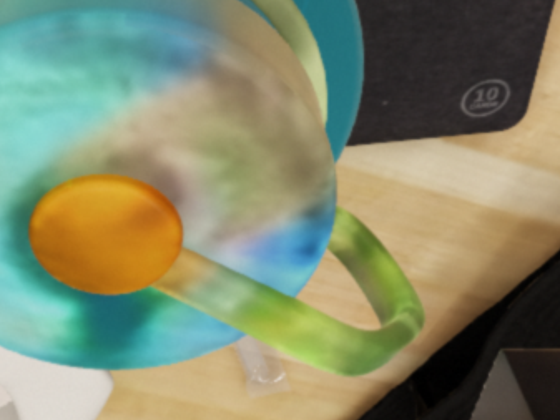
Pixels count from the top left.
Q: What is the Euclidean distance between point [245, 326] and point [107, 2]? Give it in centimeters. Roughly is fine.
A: ~6 cm.
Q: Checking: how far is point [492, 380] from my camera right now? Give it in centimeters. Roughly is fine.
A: ~9 cm.
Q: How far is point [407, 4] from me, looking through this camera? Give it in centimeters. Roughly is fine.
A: ~31 cm.
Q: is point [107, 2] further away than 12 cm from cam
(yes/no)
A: No.
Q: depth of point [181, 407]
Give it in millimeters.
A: ~475 mm.
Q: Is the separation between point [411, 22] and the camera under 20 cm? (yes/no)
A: No.
